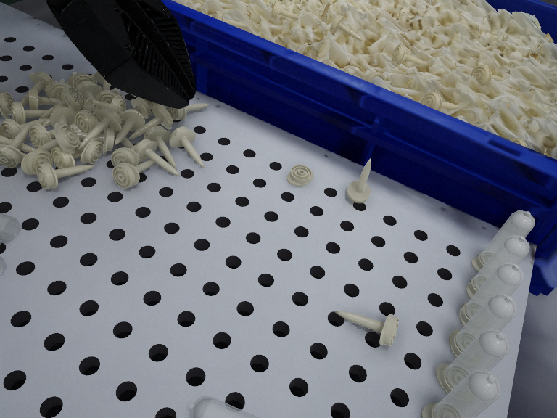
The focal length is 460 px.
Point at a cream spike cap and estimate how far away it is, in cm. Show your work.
Position in the image: (294, 177)
Edge pixels: (290, 171), (310, 181)
Size in the image = √((310 − 290)² + (181 − 171)²) = 22 px
Real size ≈ 1.8 cm
Distance from the camera = focal length × real size ÷ size in the image = 460 × 1.8 ÷ 22 = 37.6 cm
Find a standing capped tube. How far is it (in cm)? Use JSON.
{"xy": [483, 385], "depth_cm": 20.1}
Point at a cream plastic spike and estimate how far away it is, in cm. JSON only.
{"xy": [355, 189], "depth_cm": 34.5}
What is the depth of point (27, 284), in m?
0.26
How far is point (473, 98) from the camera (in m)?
0.39
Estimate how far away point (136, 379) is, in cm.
23.4
